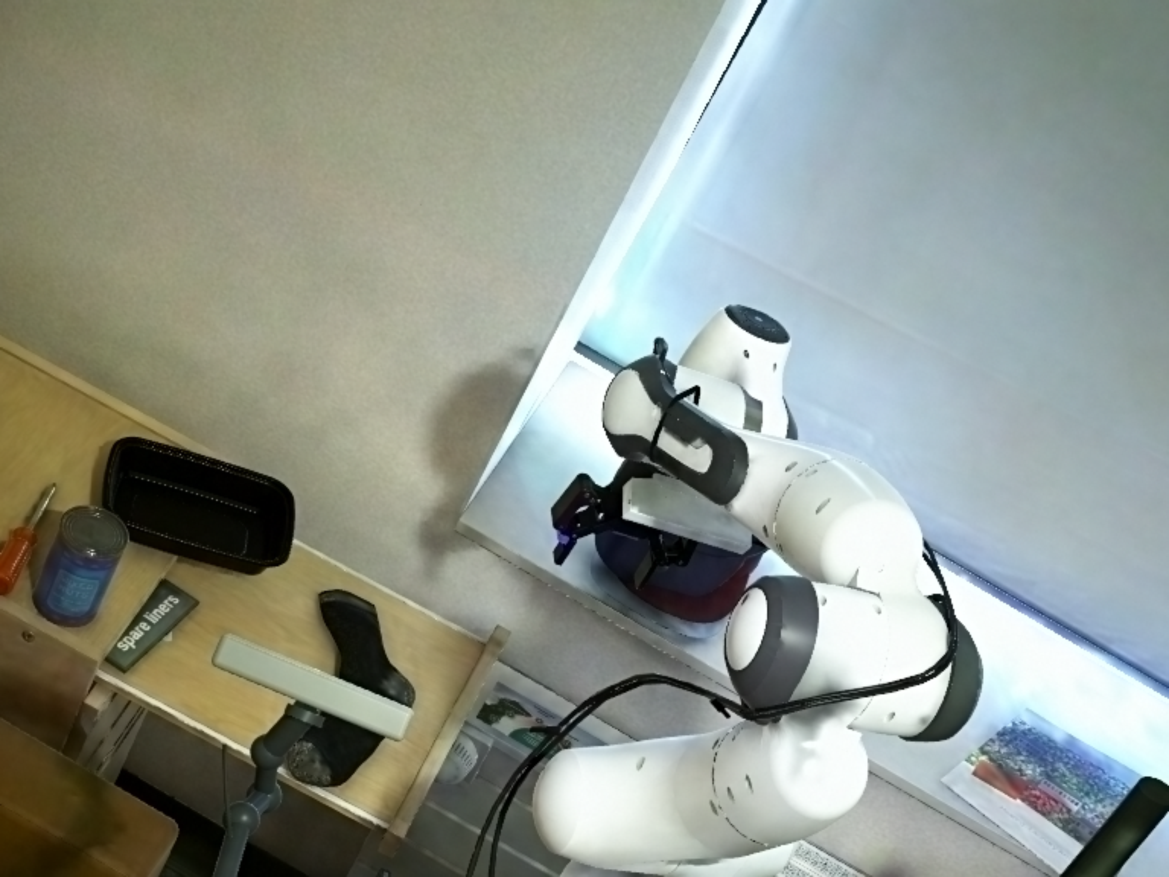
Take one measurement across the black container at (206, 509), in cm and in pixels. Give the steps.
Physical size ≈ 22.4 cm
Edges: (103, 480), (293, 535)
Apparent size = √((293 − 103)² + (535 − 480)²) = 198 px
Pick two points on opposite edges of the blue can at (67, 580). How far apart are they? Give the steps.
Physical size ≈ 7.3 cm
Edges: (41, 569), (104, 596)
Apparent size = √((104 − 41)² + (596 − 569)²) = 69 px
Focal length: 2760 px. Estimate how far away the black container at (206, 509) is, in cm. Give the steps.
Distance = focal length × physical size / apparent size = 2760 × 22.4 / 198 = 312.2 cm
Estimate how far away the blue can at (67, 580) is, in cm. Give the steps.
Distance = focal length × physical size / apparent size = 2760 × 7.3 / 69 = 292.0 cm
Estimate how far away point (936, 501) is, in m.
3.497
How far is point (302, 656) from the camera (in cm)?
312.6
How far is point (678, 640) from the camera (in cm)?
327.7
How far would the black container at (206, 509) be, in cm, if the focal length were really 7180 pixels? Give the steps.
Distance = focal length × physical size / apparent size = 7180 × 22.4 / 198 = 812.3 cm
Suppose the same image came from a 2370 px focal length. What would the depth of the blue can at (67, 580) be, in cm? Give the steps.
Distance = focal length × physical size / apparent size = 2370 × 7.3 / 69 = 250.7 cm
